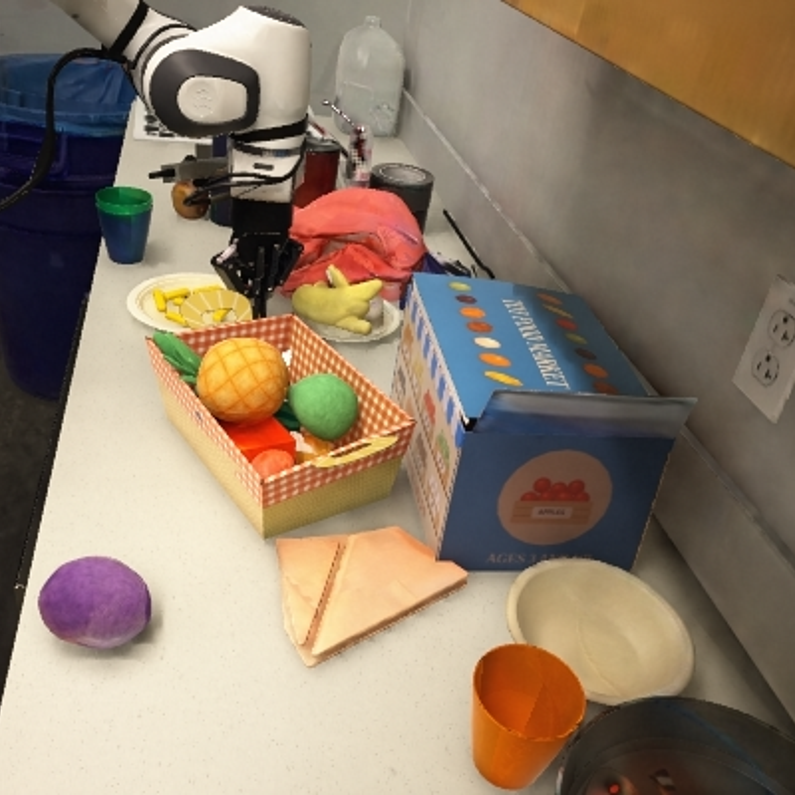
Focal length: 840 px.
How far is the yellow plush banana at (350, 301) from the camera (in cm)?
114.4
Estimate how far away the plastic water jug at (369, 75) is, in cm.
189.0
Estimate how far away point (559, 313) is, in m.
0.885
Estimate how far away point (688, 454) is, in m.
0.827
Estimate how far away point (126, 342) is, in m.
1.048
